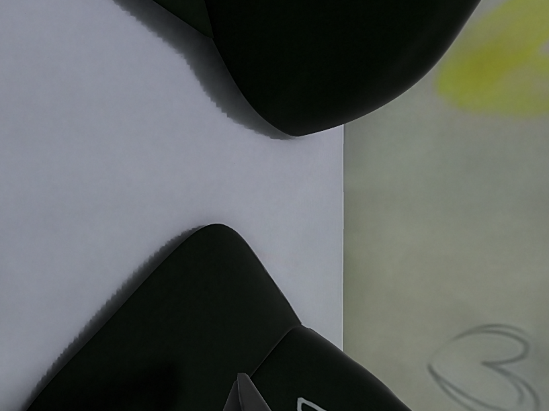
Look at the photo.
### If we only count the gripper's forward direction, how far is the surface at (370, 375) from the fingertips?
6.7 centimetres

### What lateral and vertical jog brings the TCP onto the line toward the surface at (198, 64)?
left by 1.8 centimetres, up by 11.3 centimetres

### Give the up/down error between the gripper's forward axis and the surface at (48, 180), measured in the wrist camera view.
up by 7.0 centimetres

### How far forward along the approach axis does the surface at (48, 180) sit relative to the gripper's fingertips?
2.0 centimetres

